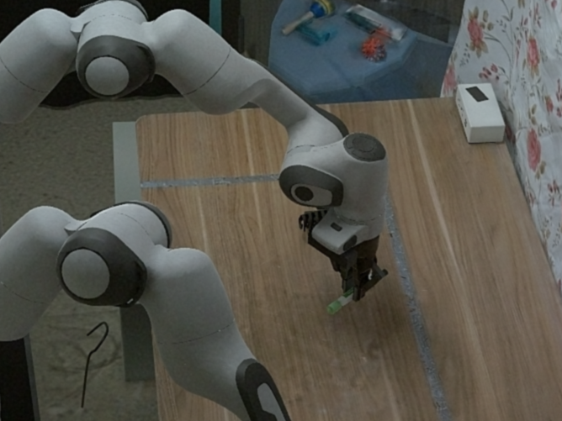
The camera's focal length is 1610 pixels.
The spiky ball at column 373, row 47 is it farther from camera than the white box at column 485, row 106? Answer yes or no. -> Yes.
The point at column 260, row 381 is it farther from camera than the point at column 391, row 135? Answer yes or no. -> No.
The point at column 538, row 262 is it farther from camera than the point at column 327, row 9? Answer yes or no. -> No.
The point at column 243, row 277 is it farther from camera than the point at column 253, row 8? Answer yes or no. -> No.
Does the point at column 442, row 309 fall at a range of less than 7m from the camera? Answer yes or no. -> Yes.
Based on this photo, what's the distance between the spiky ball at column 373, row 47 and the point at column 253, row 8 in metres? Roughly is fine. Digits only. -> 0.5
